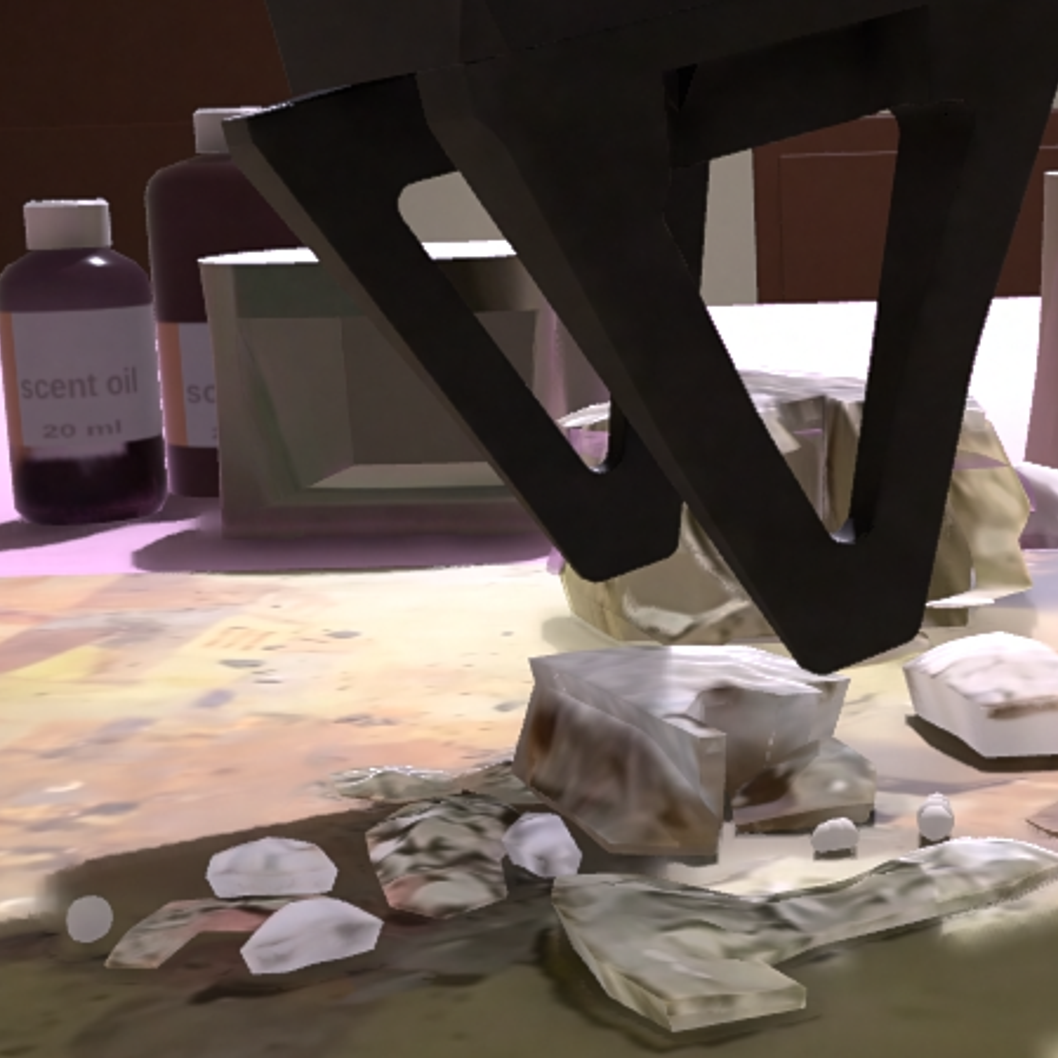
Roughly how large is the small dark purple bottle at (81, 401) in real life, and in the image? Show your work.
True span ~ 6.4 cm
Edges: (69, 247), (92, 522)
Span in pixels = sqrt((92 - 69)**2 + (522 - 247)**2) = 276 px
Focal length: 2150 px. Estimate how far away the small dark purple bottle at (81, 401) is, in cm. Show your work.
Depth = focal length * true span / span in pixels = 2150 * 6.4 / 276 = 49.9 cm
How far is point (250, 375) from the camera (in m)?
0.471
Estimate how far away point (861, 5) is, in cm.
20.7
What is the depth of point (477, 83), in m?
0.195
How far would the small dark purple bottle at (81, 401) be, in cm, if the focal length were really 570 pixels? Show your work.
Depth = focal length * true span / span in pixels = 570 * 6.4 / 276 = 13.2 cm
